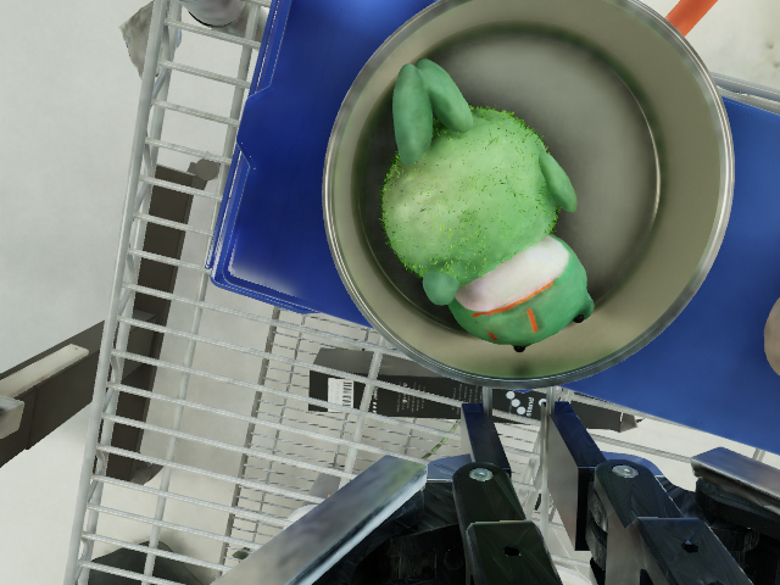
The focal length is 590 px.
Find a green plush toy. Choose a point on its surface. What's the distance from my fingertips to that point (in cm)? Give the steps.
Where the fingertips would meet: at (513, 434), depth ≈ 16.7 cm
Green plush toy: at (490, 206), depth ≈ 13.7 cm
Forward = object depth − fingertip depth = 13.7 − 16.7 = -3.0 cm
Right of the fingertips ≈ -1.1 cm
Down from the fingertips ≈ -6.0 cm
Straight-line distance = √(forward² + right² + down²) = √((-3.0)² + (-1.1)² + (-6.0)²) = 6.8 cm
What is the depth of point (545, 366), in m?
0.16
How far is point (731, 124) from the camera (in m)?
0.17
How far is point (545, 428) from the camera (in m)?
0.16
